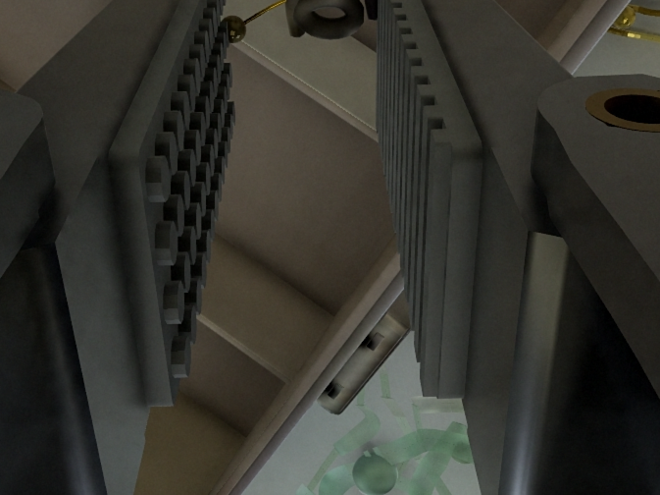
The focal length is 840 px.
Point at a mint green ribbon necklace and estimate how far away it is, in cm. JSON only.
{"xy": [379, 463], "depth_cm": 26.5}
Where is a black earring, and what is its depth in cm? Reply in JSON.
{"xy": [352, 21], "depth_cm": 10.3}
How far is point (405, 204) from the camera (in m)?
0.076
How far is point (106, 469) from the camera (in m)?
0.052
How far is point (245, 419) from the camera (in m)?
0.282
